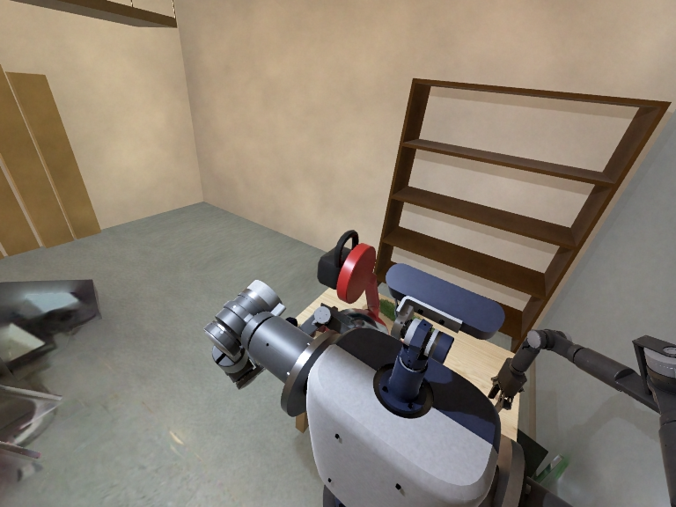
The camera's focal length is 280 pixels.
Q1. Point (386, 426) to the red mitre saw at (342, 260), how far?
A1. 70.9 centimeters.

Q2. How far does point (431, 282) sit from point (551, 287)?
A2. 215.8 centimeters.

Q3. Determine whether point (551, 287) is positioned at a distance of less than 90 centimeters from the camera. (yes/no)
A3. No.

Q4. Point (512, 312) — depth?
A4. 254.3 centimeters.

